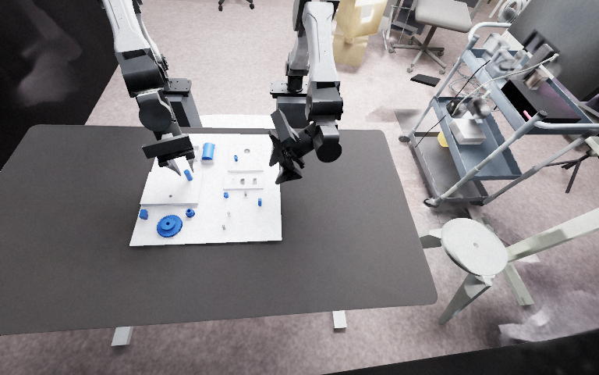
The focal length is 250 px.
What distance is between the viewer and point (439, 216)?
164.7 centimetres

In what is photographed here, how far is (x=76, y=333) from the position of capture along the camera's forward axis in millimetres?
1145

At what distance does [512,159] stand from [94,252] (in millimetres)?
1985

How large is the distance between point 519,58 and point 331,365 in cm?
173.6

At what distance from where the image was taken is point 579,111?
44.81 inches

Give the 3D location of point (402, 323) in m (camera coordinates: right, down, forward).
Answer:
(0.541, 0.713, 1.289)

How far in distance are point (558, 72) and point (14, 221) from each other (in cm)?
202.4

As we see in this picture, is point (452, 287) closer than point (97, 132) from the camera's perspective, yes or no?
No

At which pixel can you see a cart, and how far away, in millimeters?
[451, 180], 1723 millimeters

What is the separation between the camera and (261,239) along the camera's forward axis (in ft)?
2.164

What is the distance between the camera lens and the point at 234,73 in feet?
7.387

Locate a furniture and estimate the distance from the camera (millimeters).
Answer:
(526, 248), 1346 millimeters

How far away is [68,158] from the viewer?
0.744 m

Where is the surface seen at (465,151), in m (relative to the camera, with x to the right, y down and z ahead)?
(1.006, -0.215, 1.494)

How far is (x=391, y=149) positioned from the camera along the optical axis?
193.2cm

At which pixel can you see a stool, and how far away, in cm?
[490, 259], 104.2 cm

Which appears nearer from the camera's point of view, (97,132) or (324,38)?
(324,38)

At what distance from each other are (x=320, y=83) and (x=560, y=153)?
1.406m

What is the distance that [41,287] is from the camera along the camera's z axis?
561 mm

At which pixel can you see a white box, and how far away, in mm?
(473, 133), 1444 mm

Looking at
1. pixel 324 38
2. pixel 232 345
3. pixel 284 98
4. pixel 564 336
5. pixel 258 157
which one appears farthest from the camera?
pixel 564 336
